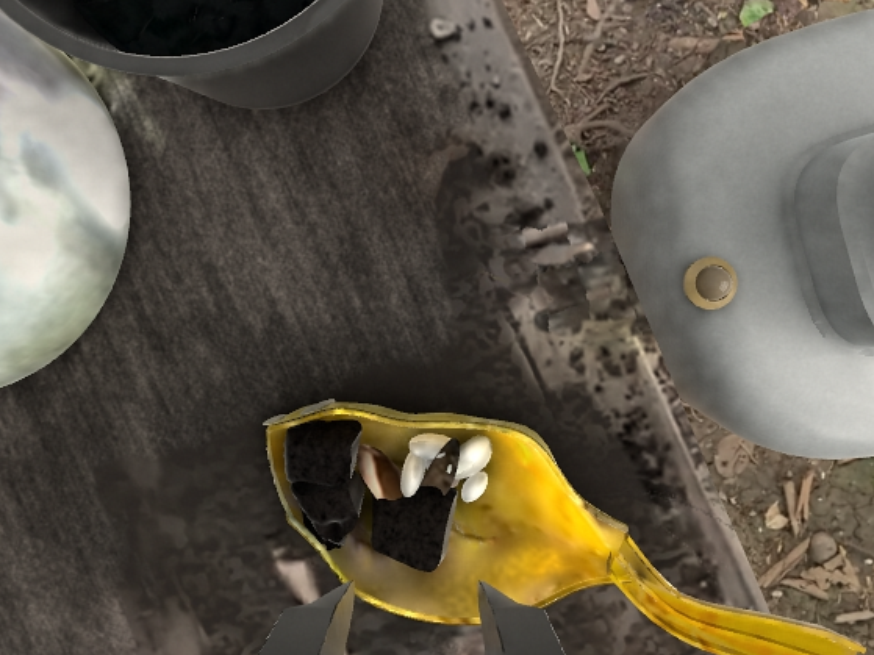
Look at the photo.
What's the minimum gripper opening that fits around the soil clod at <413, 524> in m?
Approximately 0.033 metres

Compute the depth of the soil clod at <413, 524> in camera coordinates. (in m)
Approximately 0.226 metres

